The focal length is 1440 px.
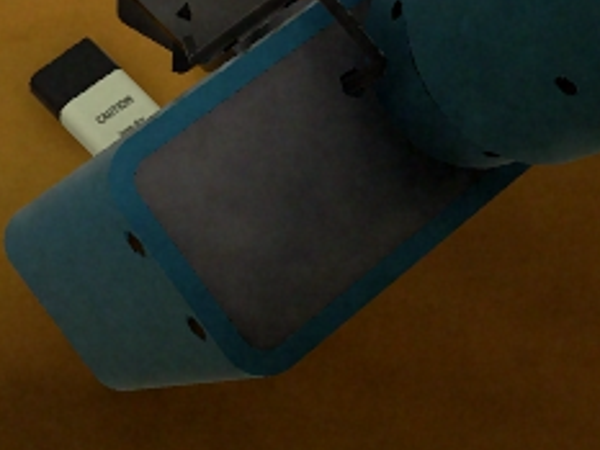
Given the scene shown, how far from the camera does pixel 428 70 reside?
23.1cm

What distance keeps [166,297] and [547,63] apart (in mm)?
76

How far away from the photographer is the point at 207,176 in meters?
0.239

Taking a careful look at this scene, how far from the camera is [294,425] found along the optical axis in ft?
1.294

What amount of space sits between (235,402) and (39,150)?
0.098 meters

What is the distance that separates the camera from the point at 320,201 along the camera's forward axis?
0.247 metres

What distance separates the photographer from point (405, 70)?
9.56 inches

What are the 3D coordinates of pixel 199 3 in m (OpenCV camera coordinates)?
(-0.022, -0.049, 0.324)

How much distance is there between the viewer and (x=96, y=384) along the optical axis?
0.394 m

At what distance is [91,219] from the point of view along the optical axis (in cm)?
24.7

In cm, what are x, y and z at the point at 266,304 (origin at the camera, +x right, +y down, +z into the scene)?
(-0.6, 1.3, 24.0)

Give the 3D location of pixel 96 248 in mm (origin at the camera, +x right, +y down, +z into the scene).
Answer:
(-36, 4, 254)

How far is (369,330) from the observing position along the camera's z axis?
1.347 feet

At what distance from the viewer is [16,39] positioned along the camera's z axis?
0.445 m
